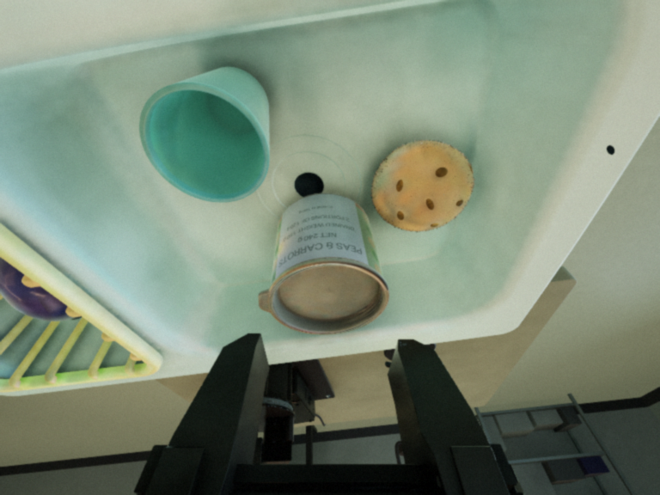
**Question:** Tell me the distance from the viewpoint to the brown spotted ball at <422, 204>. Tell me briefly.
**Answer:** Its depth is about 142 millimetres.

**Question:** Depth comparison between the can at <345, 229> and the teal cup at <196, 154>: which is farther? Tell me briefly.
**Answer:** The can is further.

**Question:** How far into the scene is the yellow dish rack at <43, 271>, counting from the camera? Tell me briefly.
**Answer:** 117 millimetres or so.

**Question:** Work out how far the point at <51, 161> is from the camera's viewpoint. Tell me briefly.
**Answer:** I'd estimate 116 millimetres.

